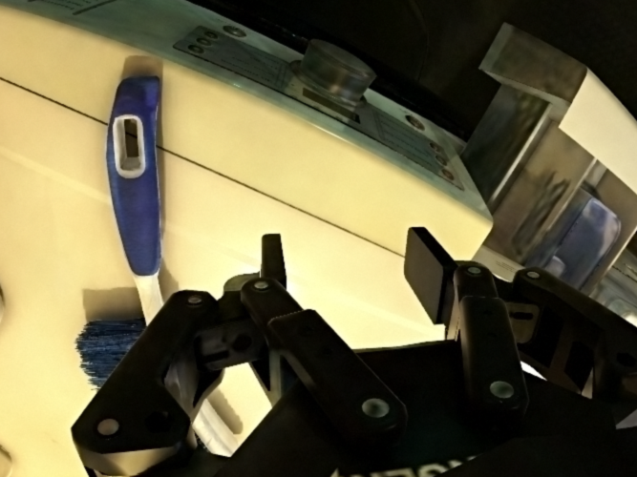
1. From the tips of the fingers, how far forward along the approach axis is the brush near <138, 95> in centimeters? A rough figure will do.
7 cm
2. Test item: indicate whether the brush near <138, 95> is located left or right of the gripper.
left
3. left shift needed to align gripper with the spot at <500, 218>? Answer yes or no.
no
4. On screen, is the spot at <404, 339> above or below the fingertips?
below
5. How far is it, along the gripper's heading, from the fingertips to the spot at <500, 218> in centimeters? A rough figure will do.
19 cm
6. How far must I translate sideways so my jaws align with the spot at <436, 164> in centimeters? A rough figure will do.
right by 8 cm
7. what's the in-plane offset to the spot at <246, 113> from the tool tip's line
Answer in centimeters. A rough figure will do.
left by 4 cm and up by 4 cm
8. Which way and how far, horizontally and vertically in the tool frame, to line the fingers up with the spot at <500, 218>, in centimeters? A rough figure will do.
right by 19 cm and down by 7 cm
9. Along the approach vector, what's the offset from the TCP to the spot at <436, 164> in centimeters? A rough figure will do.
11 cm
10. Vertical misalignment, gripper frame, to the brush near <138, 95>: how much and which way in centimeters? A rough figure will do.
up by 6 cm
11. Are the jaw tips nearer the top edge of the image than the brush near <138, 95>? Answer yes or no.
no
